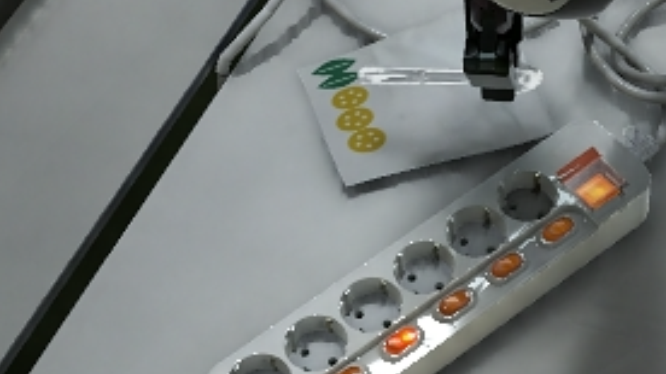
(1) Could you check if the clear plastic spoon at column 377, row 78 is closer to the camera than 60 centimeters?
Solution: no
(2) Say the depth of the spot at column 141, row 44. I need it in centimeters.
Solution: 125.7 centimeters
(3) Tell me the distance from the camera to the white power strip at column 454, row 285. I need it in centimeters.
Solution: 107.3 centimeters
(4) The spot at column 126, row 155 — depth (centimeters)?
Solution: 120.1 centimeters
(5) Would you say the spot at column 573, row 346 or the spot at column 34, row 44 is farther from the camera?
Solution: the spot at column 34, row 44
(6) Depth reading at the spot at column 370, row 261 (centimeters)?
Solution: 108.6 centimeters
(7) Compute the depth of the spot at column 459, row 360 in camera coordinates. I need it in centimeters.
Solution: 108.5 centimeters
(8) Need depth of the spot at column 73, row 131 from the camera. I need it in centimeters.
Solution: 121.7 centimeters
